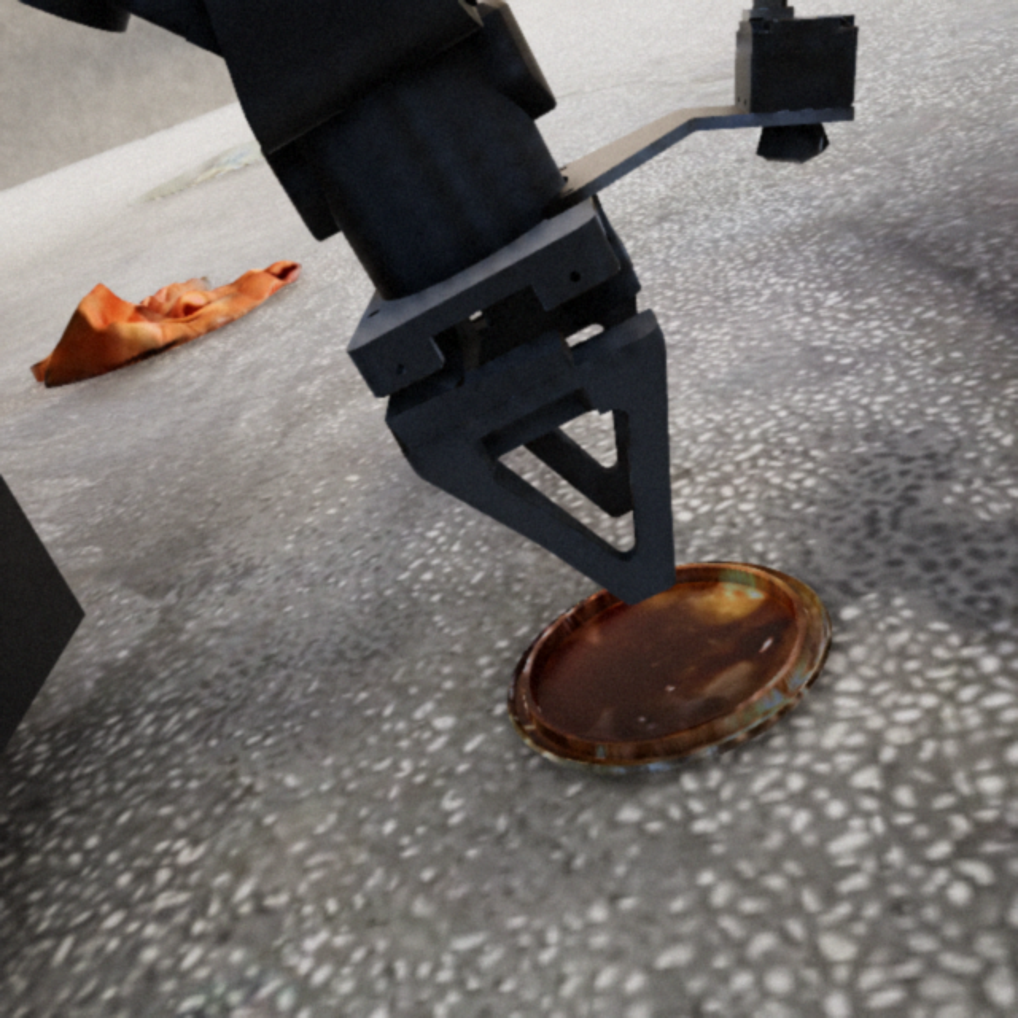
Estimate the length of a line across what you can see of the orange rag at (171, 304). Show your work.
Physical size ≈ 24.5 cm
Endpoints: (57, 343), (298, 263)
Apparent size = sqrt((298 - 57)^2 + (343 - 263)^2) = 254 px
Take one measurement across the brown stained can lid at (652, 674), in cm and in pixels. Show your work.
Physical size ≈ 10.6 cm
Endpoints: (510, 721), (829, 617)
Apparent size = sqrt((829 - 510)^2 + (721 - 617)^2) = 336 px
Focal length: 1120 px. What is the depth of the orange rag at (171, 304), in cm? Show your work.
Distance = focal length * physical size / apparent size = 1120 * 24.5 / 254 = 108.0 cm
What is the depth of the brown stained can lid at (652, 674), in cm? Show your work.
Distance = focal length * physical size / apparent size = 1120 * 10.6 / 336 = 35.3 cm
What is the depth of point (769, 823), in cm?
28.8
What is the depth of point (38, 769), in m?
0.45
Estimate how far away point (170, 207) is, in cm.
210.8
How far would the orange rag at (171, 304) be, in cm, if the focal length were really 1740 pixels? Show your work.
Distance = focal length * physical size / apparent size = 1740 * 24.5 / 254 = 167.8 cm
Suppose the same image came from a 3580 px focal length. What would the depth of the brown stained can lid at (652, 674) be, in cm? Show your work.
Distance = focal length * physical size / apparent size = 3580 * 10.6 / 336 = 112.9 cm
